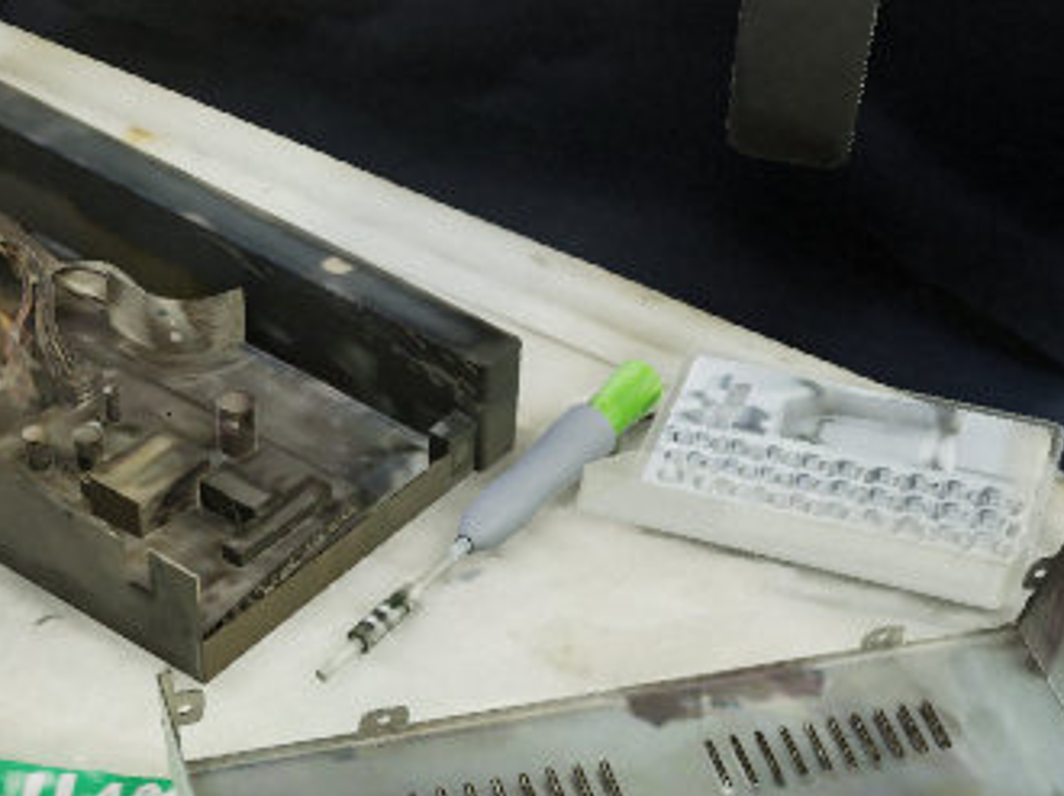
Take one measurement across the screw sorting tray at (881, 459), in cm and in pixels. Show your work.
Actual size ≈ 12.4 cm
Edges: (651, 426), (1041, 520)
Apparent size = sqrt((1041 - 651)^2 + (520 - 426)^2) = 401 px
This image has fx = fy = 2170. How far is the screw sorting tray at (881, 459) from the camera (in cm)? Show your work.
Distance from the camera = focal length * actual size / apparent size = 2170 * 12.4 / 401 = 67.1 cm
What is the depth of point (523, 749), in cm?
54.7
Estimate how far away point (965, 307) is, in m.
0.813
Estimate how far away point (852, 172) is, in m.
0.873
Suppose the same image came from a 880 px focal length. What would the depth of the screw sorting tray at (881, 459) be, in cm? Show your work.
Distance from the camera = focal length * actual size / apparent size = 880 * 12.4 / 401 = 27.2 cm
